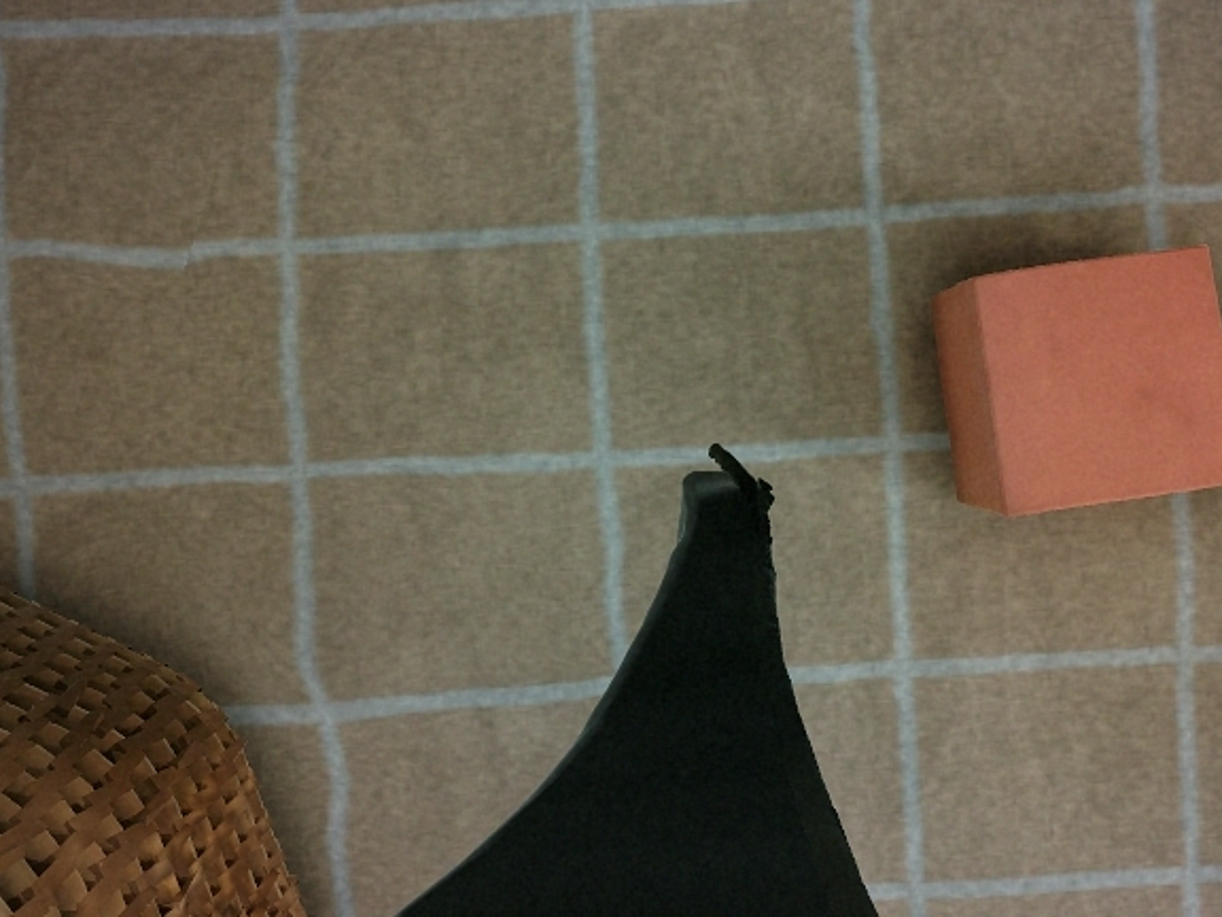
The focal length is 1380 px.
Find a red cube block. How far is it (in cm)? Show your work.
Position in the image: (1066, 359)
Opposite edges: (1069, 261), (1103, 502)
Size in pixels = sqrt((1103 - 1069)**2 + (502 - 261)**2) = 243 px
Actual size ~ 3.5 cm
Distance from the camera = focal length * actual size / size in pixels = 1380 * 3.5 / 243 = 19.9 cm
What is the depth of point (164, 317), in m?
0.24
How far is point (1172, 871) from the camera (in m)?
0.24
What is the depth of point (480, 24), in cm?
23.4
